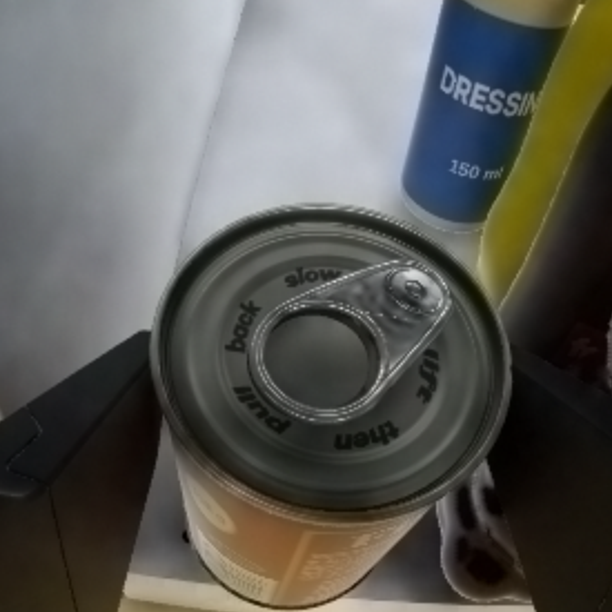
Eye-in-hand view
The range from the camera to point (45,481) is 6 cm.
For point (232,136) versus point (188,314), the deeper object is point (232,136).
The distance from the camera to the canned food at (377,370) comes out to 10 cm.
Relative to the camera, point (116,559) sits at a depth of 8 cm.
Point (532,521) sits 9 cm from the camera.
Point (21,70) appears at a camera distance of 8 cm.
